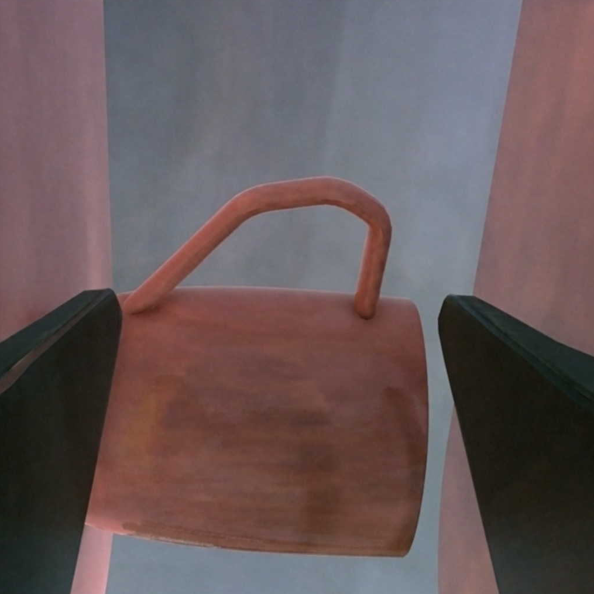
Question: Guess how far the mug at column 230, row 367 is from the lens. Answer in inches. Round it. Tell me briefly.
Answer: Maybe 7 in.

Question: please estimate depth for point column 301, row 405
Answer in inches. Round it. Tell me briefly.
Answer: 7 in from the camera.

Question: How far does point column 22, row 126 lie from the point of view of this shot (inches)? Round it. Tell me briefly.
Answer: The camera is 7 in from point column 22, row 126.

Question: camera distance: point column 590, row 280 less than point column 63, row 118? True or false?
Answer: True.

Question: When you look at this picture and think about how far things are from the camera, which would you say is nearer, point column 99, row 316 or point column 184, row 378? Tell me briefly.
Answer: Point column 99, row 316 is in front.

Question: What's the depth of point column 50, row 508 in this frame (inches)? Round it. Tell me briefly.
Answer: I'd say 4 in.

